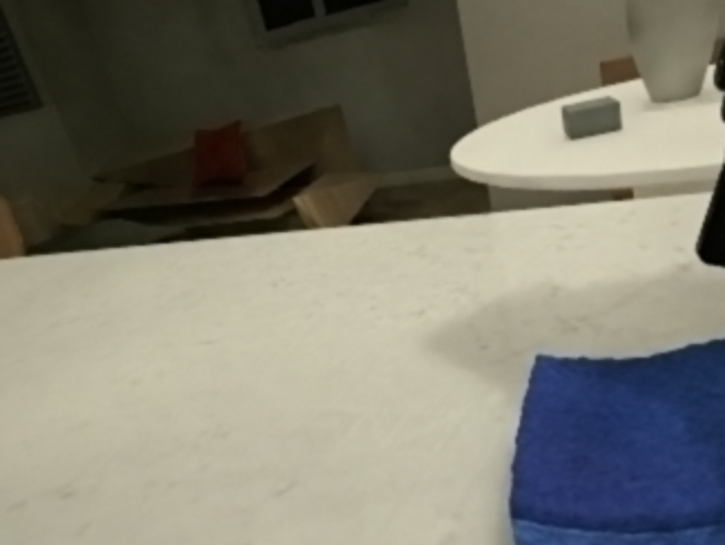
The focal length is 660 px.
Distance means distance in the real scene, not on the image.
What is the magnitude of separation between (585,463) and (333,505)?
8.1 cm

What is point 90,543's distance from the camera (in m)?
0.207

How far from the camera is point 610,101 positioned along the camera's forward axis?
1.426 metres

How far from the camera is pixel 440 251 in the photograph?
1.305ft

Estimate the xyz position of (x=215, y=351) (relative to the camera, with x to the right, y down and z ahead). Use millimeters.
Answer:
(-72, 41, 334)

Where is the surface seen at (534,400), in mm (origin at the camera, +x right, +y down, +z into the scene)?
(47, 35, 175)

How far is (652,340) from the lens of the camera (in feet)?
0.776

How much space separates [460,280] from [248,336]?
0.113 m

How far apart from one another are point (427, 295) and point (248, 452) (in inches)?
5.30

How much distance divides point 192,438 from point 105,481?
33 mm

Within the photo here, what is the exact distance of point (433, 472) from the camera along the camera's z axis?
19.6cm

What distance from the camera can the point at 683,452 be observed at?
0.139m

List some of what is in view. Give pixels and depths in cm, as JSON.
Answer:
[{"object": "box", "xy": [594, 110], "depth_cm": 141.6}]

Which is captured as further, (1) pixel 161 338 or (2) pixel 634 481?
(1) pixel 161 338

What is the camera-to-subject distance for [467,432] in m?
0.211

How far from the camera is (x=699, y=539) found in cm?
12.4
